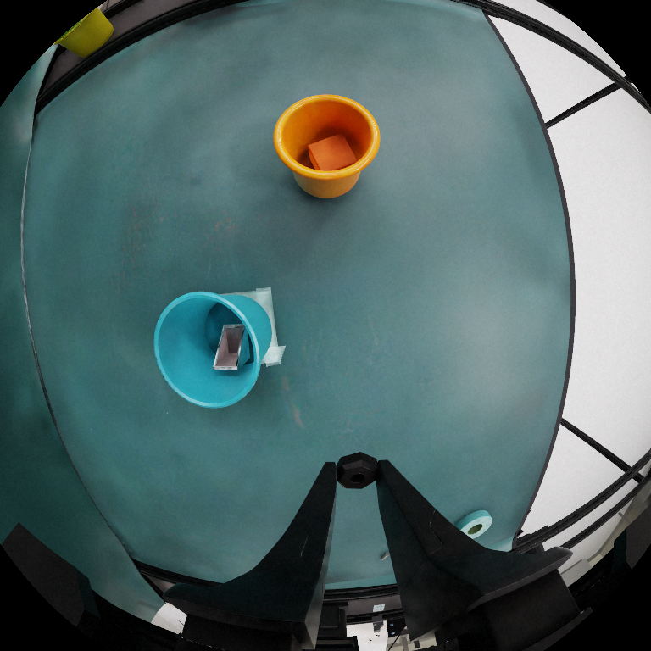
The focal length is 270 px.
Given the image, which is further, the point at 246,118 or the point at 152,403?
the point at 152,403

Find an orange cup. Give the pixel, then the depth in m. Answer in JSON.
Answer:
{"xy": [355, 128], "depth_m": 0.139}

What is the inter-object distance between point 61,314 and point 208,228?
0.725 ft

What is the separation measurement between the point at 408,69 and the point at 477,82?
7.7 cm

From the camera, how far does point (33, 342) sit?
0.210 meters

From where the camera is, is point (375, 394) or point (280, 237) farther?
point (375, 394)

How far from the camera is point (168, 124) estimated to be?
0.569ft

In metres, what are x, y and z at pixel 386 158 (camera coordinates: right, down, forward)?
(0.048, -0.133, 0.183)

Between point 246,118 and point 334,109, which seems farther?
point 246,118

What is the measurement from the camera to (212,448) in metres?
0.228

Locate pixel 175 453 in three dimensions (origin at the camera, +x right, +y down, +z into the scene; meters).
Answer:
(-0.157, 0.135, 0.231)

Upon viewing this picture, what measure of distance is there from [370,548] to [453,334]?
281 mm

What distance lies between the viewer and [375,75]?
16.7cm

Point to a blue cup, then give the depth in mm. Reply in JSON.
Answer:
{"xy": [192, 368], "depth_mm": 169}

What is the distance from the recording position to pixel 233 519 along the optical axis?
0.810ft

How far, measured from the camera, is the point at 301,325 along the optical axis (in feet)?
0.678

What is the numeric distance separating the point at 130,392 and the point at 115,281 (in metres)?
0.112

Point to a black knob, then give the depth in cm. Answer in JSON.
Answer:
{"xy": [359, 467], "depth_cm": 9.3}

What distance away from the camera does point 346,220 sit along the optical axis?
193 millimetres

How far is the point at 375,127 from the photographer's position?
0.399ft
